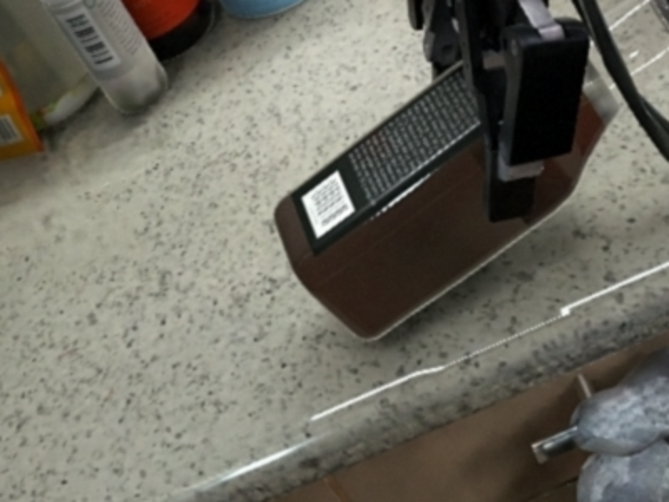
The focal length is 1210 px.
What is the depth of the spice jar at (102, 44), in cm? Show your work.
Physical size ≈ 3.9 cm
Endpoints: (80, 59), (135, 24)
Apparent size = sqrt((135 - 80)^2 + (59 - 24)^2) = 65 px
Distance = focal length * physical size / apparent size = 1210 * 3.9 / 65 = 72.6 cm
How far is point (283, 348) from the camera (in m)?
0.609
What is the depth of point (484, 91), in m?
0.488
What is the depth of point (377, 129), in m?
0.551
